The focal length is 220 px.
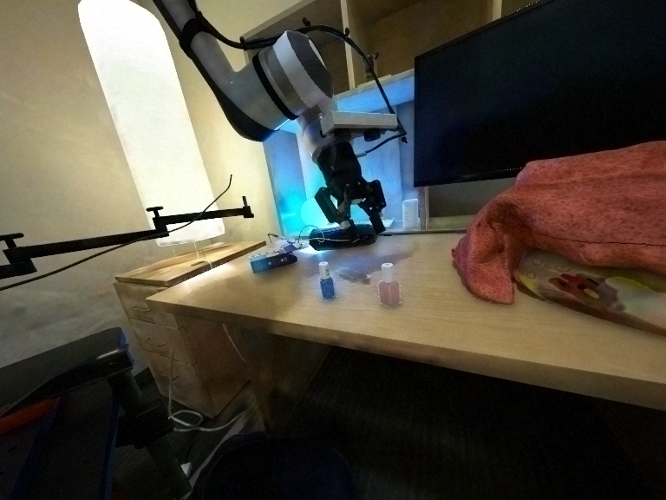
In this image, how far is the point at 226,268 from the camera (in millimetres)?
690

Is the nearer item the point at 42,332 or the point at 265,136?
the point at 265,136

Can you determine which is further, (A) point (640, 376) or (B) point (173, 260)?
(B) point (173, 260)

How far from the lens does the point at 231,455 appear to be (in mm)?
694

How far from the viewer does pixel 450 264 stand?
1.589 ft

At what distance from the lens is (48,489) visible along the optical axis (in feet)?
0.54

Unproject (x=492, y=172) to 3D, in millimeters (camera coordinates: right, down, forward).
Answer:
(375, -182, 521)

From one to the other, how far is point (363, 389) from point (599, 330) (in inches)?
39.45

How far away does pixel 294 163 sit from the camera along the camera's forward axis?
107.9cm

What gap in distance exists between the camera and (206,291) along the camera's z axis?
0.54 meters

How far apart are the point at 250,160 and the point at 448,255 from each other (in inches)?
46.30

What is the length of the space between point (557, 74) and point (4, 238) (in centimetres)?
104.4

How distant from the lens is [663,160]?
0.24 metres

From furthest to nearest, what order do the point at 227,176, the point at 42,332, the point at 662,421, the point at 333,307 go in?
the point at 227,176 > the point at 42,332 > the point at 662,421 > the point at 333,307

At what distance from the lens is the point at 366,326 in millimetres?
319

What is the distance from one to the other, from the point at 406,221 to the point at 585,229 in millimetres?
554

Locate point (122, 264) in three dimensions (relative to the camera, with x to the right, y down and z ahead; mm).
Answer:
(-1117, 76, 1182)
